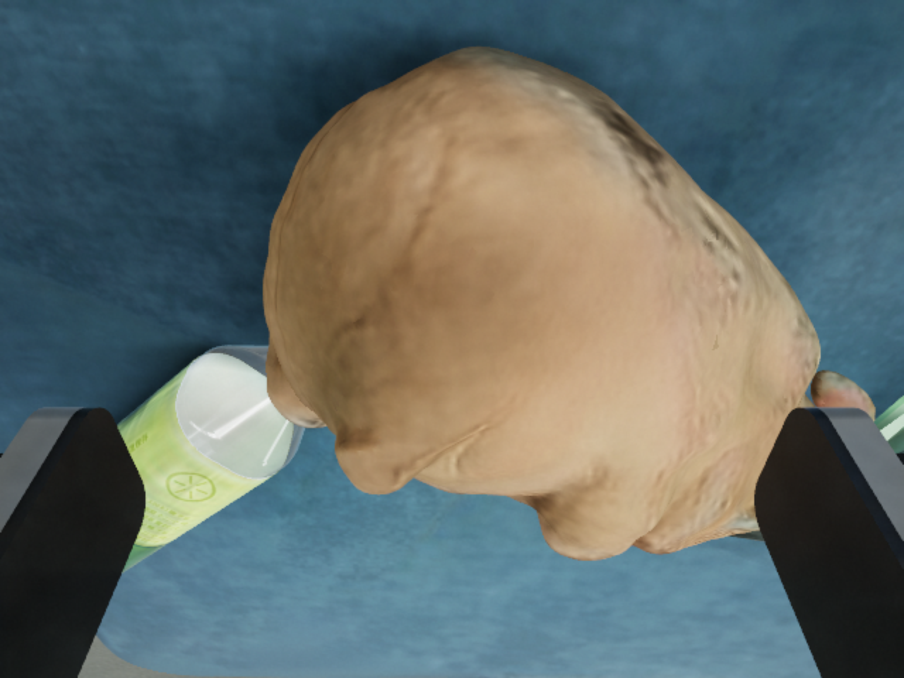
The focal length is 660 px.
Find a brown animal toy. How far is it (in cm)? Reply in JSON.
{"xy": [397, 310], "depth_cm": 14.8}
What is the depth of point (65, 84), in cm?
23.4
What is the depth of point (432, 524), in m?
0.412
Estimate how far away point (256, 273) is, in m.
0.287
